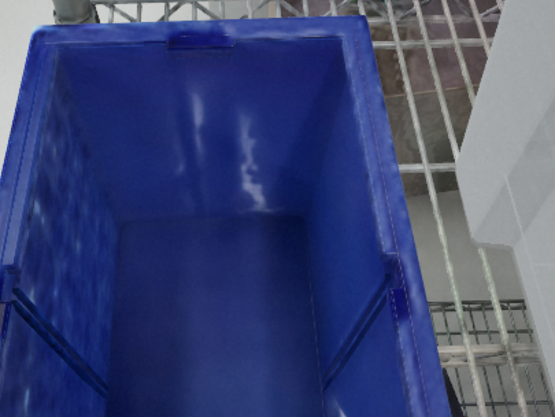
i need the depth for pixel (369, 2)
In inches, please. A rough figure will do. 18 in
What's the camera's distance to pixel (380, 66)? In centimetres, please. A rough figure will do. 106 cm
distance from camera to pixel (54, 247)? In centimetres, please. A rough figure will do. 24 cm
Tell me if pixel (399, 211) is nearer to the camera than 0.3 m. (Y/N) Y
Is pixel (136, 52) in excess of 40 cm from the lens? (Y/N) N
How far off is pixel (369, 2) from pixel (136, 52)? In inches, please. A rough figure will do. 10 in
